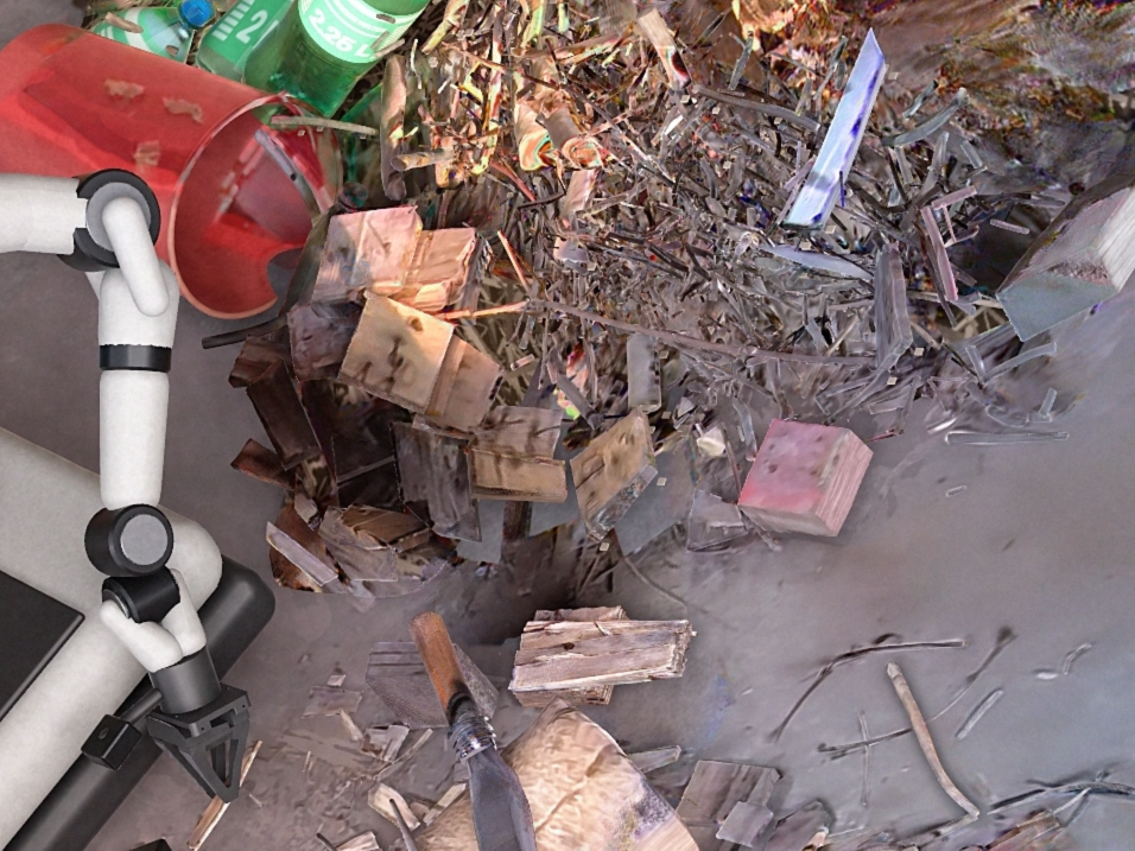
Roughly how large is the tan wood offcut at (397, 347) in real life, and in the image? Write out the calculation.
True size ≈ 9.1 cm
Endpoints: (379, 397), (413, 308)
Size in pixels = √((413 - 379)² + (397 - 308)²) = 95 px
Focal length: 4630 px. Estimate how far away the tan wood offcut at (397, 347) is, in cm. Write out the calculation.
Depth = focal length × true size / size in pixels = 4630 × 9.1 / 95 = 443.5 cm
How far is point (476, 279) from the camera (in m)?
4.278
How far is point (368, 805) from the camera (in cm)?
418.7
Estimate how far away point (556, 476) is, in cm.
425.9
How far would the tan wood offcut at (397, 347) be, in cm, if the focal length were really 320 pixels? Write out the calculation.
Depth = focal length × true size / size in pixels = 320 × 9.1 / 95 = 30.7 cm
